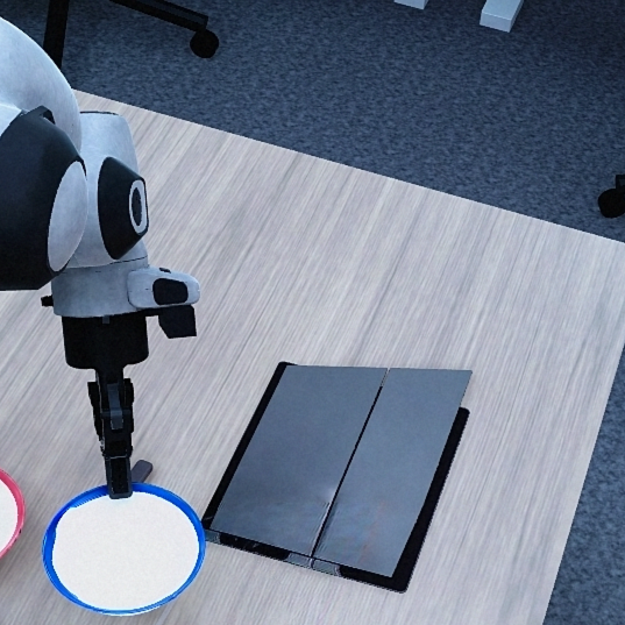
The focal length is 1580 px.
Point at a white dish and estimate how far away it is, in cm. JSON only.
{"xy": [121, 555], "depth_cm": 145.1}
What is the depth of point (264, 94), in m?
3.256
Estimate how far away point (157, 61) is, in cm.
329.5
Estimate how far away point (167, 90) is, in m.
3.230
